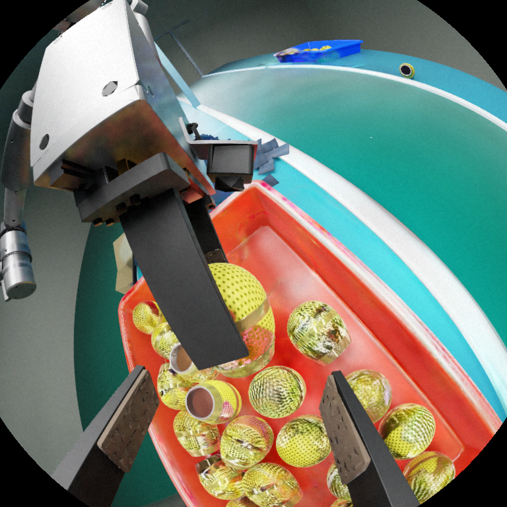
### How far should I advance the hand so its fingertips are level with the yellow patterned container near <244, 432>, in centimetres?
Roughly 5.0cm

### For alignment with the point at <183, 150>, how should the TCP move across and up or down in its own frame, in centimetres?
Left 2.0cm, up 10.5cm

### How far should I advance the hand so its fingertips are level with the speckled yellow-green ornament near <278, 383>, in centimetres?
Roughly 6.7cm

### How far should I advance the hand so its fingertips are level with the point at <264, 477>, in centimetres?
Roughly 1.1cm

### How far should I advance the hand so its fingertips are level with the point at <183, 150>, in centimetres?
Roughly 1.5cm

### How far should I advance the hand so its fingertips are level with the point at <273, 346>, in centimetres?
Roughly 3.6cm

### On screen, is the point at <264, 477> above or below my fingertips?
Below

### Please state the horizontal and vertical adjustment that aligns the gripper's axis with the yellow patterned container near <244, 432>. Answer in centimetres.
Left 0.1cm, down 12.0cm

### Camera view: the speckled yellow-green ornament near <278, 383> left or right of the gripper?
Right

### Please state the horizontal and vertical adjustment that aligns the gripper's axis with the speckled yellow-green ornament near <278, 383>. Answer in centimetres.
Right 2.9cm, down 6.0cm

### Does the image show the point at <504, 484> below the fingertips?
Yes

